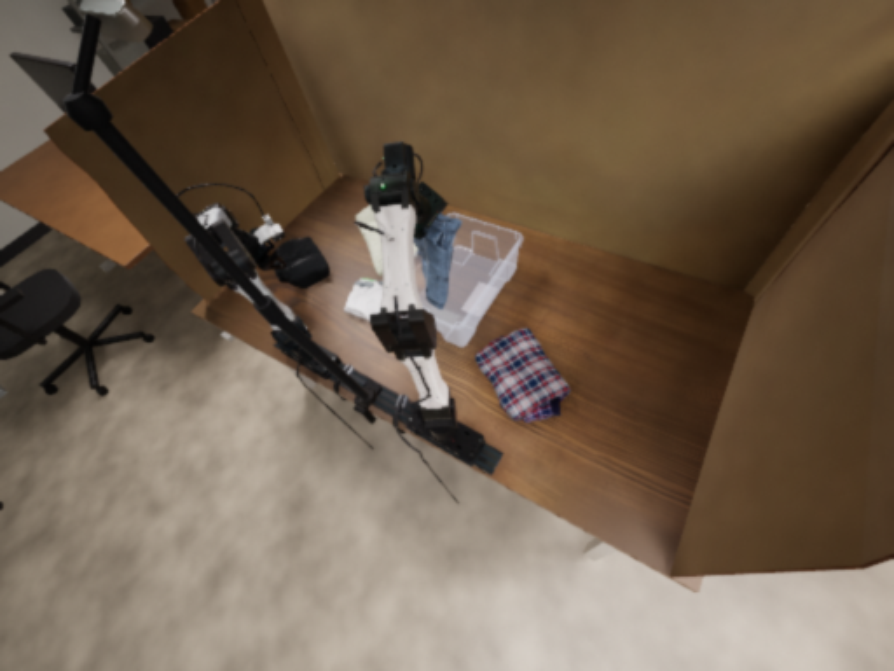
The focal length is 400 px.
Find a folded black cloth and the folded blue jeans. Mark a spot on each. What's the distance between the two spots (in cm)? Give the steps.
Folded black cloth: pixel (295, 259), depth ≈ 145.3 cm
Folded blue jeans: pixel (439, 231), depth ≈ 89.0 cm
Gap across the image ≈ 53.6 cm
Depth gap = 145.3 - 89.0 = 56.3 cm
Straight-line distance = √(gap across the image² + depth gap²) = √(53.6² + 56.3²) = 77.7 cm
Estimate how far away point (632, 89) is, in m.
0.877
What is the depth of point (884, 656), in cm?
121.7
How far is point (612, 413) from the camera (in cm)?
100.7
